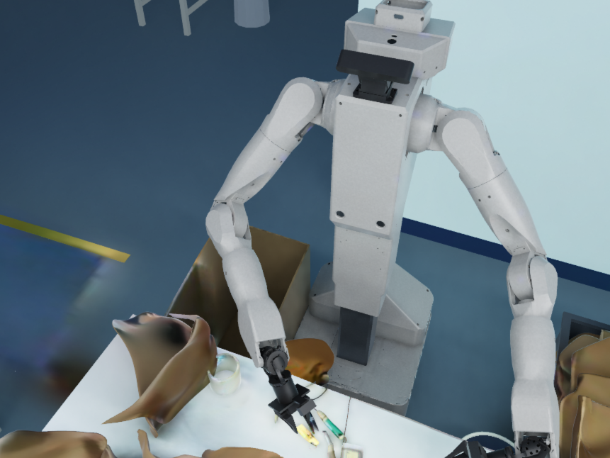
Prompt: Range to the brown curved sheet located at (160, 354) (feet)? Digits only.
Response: 5.7

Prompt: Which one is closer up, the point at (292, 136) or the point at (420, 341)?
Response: point at (292, 136)

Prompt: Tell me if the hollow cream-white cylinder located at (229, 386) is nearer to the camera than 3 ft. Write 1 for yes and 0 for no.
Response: 0

